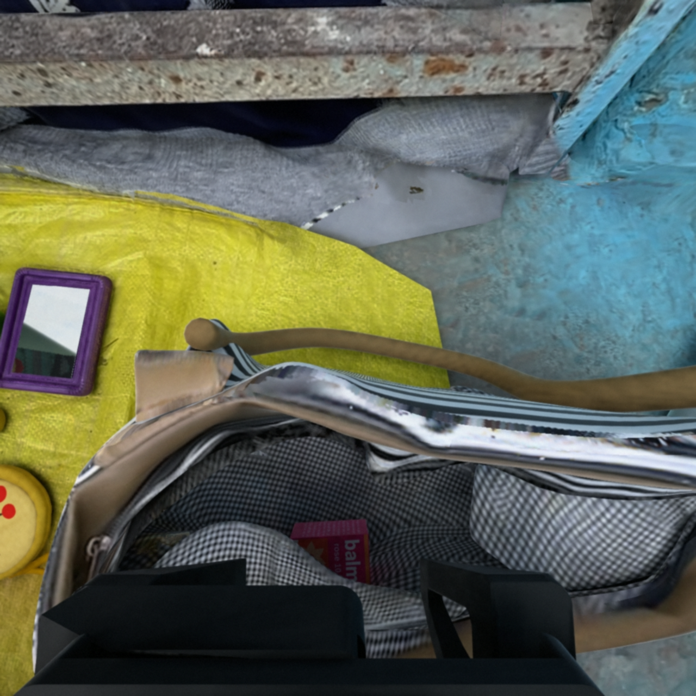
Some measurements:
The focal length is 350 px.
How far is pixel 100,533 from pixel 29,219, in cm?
About 37.9 cm.
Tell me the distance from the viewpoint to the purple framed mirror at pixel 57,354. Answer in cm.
33.7 cm or so.
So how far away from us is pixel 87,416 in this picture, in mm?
That's 341 mm.
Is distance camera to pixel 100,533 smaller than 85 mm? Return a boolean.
false
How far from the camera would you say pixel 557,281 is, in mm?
Depth: 364 mm.
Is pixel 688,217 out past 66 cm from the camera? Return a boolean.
false
